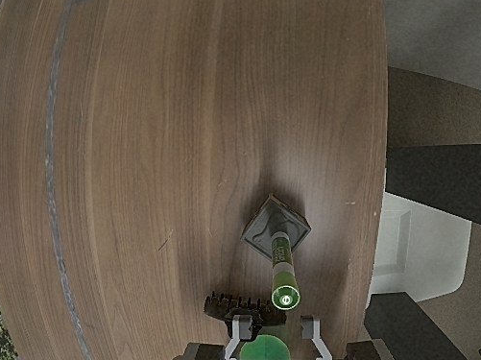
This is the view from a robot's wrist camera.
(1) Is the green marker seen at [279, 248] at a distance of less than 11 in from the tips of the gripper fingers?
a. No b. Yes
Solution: b
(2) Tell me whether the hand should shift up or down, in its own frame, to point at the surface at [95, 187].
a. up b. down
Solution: a
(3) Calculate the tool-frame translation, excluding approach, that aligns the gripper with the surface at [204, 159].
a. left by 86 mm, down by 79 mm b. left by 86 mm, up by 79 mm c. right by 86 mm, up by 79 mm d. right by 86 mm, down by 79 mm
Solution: b
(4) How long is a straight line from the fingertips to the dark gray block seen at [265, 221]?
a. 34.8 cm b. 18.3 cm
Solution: b
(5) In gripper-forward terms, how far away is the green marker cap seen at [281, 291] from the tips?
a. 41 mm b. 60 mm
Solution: b
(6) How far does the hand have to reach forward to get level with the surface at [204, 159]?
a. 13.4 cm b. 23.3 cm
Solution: b
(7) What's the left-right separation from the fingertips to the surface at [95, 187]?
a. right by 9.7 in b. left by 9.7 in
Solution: b
